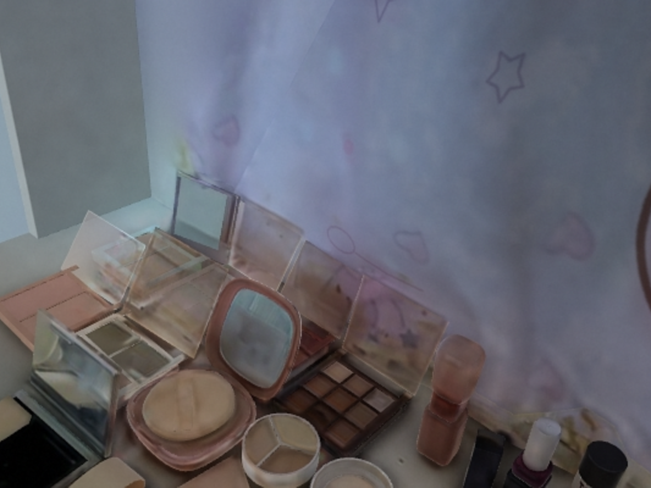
1. Out of the pink palette at [109, 272] and the compact powder puff at [211, 401], which is closer in?
(A) the pink palette
(B) the compact powder puff
B
2. Which is the closer of the two, the surface at [112, 65] or the brown eyeshadow palette at [327, 395]?
(A) the surface at [112, 65]
(B) the brown eyeshadow palette at [327, 395]
B
3. What is the Euclidean distance between the pink compact at [247, 306] and the pink palette at [109, 272]?
(A) 3.4 inches
(B) 5.2 inches
B
4. Distance of the surface at [112, 65] relative to the compact powder puff at [211, 401]?
(A) 12.5 inches
(B) 7.7 inches
(C) 20.2 inches
A
5. How far is the surface at [516, 301] from the brown eyeshadow palette at [327, 395]?
(A) 5.7 inches
(B) 11.4 inches
(C) 22.8 inches
A
6. Camera distance of the pink compact at [247, 306]?
(A) 17.1 inches
(B) 5.9 inches
(C) 3.4 inches
(D) 10.0 inches
A
